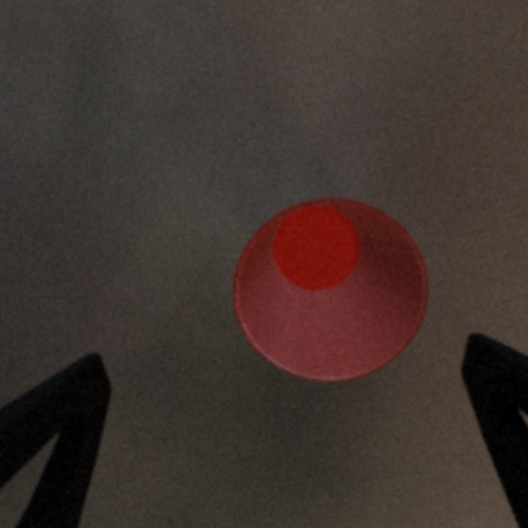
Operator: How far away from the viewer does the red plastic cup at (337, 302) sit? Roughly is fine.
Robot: approx. 9 in
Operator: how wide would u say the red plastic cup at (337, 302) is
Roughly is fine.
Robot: approx. 3 in
